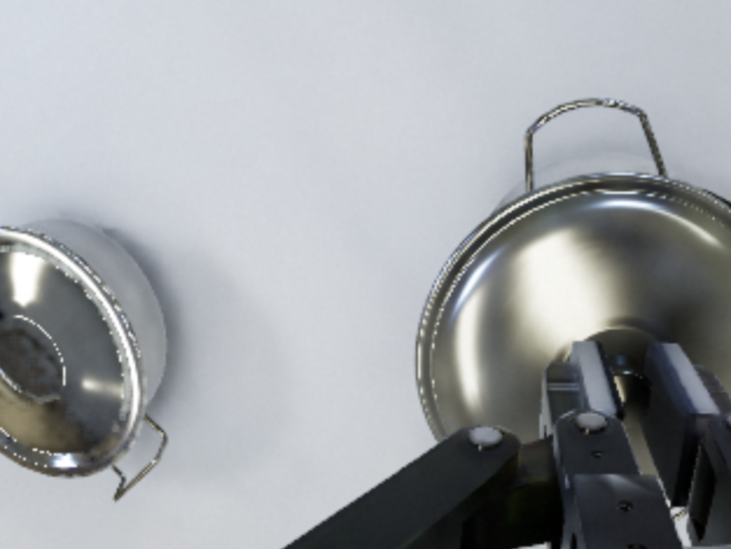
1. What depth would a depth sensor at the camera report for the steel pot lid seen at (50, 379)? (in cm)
about 25.0 centimeters
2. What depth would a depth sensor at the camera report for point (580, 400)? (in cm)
about 13.5 centimeters
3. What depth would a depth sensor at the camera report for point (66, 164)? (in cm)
about 26.5 centimeters
